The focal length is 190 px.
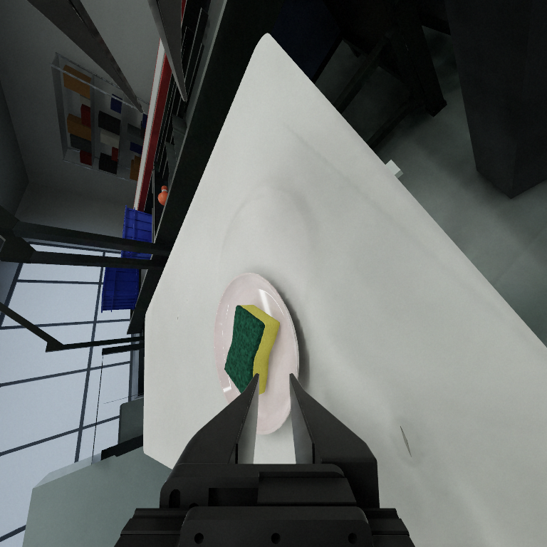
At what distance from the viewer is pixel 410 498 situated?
11.6cm

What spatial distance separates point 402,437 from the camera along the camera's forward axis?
0.400ft

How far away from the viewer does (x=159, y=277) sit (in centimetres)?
120.4

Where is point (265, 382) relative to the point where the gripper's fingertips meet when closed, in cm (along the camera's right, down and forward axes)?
(-1.0, 4.2, 7.4)

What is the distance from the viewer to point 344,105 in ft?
2.08

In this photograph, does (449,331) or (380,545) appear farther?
(449,331)

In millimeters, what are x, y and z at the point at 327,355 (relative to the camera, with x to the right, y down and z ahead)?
(48, 72, 167)

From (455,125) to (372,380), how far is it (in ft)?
3.32

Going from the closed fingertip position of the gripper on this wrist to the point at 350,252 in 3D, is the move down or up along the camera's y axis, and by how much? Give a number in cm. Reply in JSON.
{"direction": "up", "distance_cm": 10.0}

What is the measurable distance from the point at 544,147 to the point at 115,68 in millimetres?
746

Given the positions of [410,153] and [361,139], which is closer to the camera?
[361,139]

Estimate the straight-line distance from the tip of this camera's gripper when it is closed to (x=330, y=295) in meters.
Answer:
0.08

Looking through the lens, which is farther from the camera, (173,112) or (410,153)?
(173,112)

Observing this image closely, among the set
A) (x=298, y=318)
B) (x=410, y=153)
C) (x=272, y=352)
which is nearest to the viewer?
(x=298, y=318)

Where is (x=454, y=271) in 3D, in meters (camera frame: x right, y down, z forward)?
(0.104, -0.001, 0.109)

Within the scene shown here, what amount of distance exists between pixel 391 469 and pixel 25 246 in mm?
1311

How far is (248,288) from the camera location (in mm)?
266

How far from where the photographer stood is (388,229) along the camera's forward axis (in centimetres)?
13.7

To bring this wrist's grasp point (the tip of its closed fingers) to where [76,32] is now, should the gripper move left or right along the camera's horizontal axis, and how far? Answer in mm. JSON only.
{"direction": "left", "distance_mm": 118}

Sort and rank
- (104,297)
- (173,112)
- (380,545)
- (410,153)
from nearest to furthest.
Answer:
(380,545), (410,153), (173,112), (104,297)

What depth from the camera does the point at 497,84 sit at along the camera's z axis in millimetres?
301

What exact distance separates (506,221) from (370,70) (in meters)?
0.62

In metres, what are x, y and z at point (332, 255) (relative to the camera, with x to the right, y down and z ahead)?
(0.053, -0.016, 0.172)

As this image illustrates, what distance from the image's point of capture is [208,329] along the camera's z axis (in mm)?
372

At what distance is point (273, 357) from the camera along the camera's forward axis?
0.21 m

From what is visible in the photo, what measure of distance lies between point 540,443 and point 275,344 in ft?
0.57

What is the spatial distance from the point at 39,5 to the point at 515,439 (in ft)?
1.04
